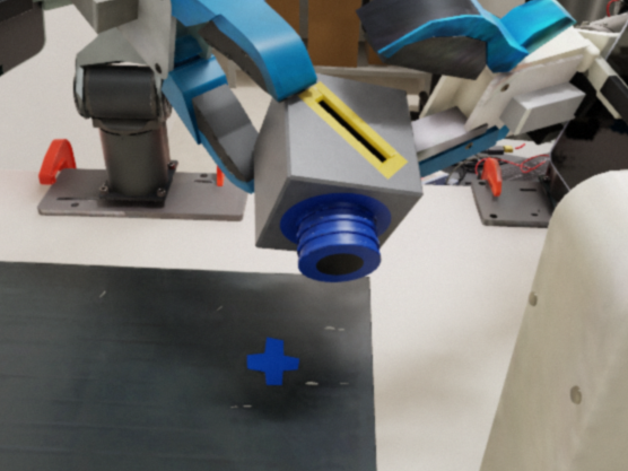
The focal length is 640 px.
Q1. Say the depth of the blue ribbed cylinder at (347, 241). (Unit: m) Round it. Format: JSON
A1. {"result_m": 0.30}

Q2. From the camera, how far is the cube at (347, 149), in m? Round it. Format: JSON
A2. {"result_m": 0.31}

Q3. Now find how far the blue ribbed cylinder at (347, 241) is from the cube at (347, 149). (Unit: m) Round it. Format: JSON
A3. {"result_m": 0.05}

Q4. distance camera the point at (523, 149)
(Unit: m) Round it. Format: JSON
A4. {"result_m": 1.13}

Q5. Where along the depth axis is the point at (234, 470), counting from the camera, in m? Round it. Format: JSON
A5. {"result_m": 0.33}

Q6. Is distance camera to the point at (97, 420) smaller than 0.25 m? Format: JSON
A6. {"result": false}

Q7. Which one is closer to the lens, the point at (236, 312) or the point at (104, 151), in this image? Format: JSON
A7. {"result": "point at (236, 312)"}

Q8. Camera distance of the point at (234, 155), in m? Round it. Format: JSON
A8. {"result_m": 0.38}

